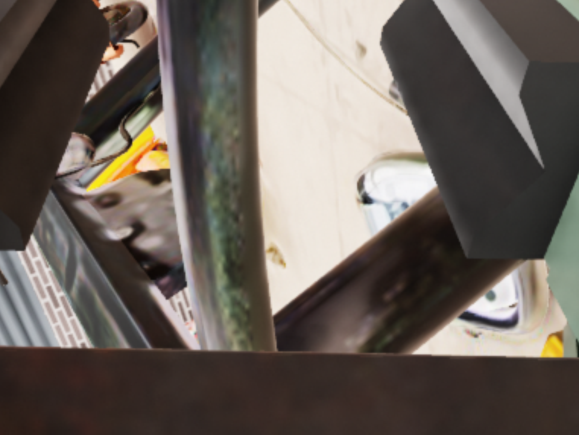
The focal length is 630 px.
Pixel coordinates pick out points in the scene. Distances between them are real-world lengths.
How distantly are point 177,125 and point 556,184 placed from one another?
0.074 meters

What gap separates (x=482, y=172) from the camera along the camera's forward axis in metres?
0.065

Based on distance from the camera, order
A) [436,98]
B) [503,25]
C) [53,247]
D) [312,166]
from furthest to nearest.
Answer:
[312,166] > [53,247] > [436,98] > [503,25]

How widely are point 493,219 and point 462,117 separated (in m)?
0.015

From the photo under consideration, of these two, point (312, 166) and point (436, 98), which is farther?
point (312, 166)

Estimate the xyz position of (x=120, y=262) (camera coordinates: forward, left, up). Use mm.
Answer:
(225, 61, -16)

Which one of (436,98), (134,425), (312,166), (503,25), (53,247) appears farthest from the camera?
(312,166)

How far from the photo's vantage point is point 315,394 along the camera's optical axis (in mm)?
25

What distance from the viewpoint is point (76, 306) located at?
0.771 feet

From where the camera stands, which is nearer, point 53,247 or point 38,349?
point 38,349

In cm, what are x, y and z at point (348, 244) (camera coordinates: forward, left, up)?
(143.4, -13.0, -5.8)

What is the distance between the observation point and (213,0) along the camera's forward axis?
4.00 inches

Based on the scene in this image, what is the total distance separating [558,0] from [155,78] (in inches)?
10.83

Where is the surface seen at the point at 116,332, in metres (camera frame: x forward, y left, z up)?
(0.207, 0.057, -0.038)

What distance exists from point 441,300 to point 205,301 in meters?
0.070

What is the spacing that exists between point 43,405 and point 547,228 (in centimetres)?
5.2

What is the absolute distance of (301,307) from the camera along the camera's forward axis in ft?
0.589

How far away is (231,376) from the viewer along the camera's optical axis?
25 mm

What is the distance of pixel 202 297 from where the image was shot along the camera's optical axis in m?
0.138

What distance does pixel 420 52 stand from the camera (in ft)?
0.283

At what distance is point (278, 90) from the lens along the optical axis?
1.465 metres

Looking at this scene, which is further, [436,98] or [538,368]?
[436,98]

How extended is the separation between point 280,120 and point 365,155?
413 mm
